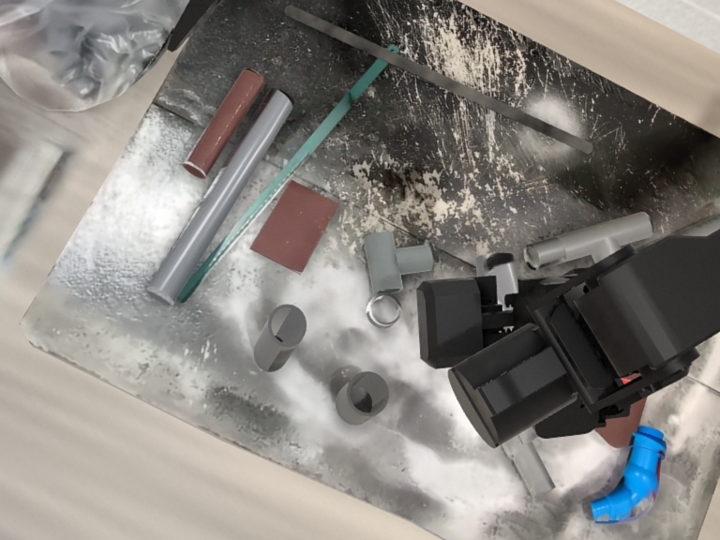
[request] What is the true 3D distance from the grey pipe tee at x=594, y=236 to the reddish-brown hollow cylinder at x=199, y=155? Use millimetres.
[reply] 342 mm.
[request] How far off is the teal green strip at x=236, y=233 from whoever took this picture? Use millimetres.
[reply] 937 mm.
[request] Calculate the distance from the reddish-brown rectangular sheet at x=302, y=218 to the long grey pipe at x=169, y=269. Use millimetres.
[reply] 123 mm.
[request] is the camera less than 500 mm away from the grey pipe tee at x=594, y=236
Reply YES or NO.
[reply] NO.
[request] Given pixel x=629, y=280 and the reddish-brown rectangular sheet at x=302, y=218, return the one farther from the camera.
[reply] The reddish-brown rectangular sheet at x=302, y=218.
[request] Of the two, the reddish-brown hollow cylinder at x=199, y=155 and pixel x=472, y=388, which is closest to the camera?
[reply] Pixel x=472, y=388.
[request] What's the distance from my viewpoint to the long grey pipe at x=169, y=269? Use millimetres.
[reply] 898 mm.
